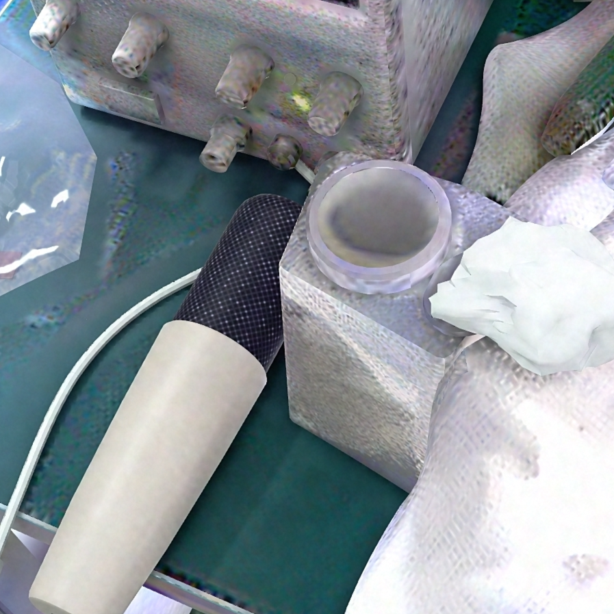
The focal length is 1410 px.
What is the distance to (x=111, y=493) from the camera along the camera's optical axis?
1.272ft

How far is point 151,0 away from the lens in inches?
16.57

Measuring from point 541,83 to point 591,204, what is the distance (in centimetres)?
5.6

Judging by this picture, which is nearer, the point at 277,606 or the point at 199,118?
the point at 277,606

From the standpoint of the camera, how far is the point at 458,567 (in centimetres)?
34.2

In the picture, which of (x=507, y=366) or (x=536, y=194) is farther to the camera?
(x=536, y=194)

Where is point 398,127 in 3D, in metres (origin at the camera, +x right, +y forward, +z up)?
(0.028, 0.427, 0.054)

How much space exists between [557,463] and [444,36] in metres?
0.167

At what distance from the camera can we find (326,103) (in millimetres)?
407

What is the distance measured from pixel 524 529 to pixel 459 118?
0.607ft

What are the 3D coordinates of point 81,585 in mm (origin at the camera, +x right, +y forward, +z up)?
(-60, 379, -74)

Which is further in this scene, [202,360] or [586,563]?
[202,360]

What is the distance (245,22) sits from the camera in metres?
0.411

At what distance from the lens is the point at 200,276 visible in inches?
16.71

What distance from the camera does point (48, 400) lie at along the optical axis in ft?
1.448

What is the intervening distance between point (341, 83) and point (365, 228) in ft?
0.196

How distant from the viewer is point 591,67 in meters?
0.457

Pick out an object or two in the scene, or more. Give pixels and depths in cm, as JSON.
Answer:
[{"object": "microphone", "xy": [127, 519], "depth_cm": 38.6}]
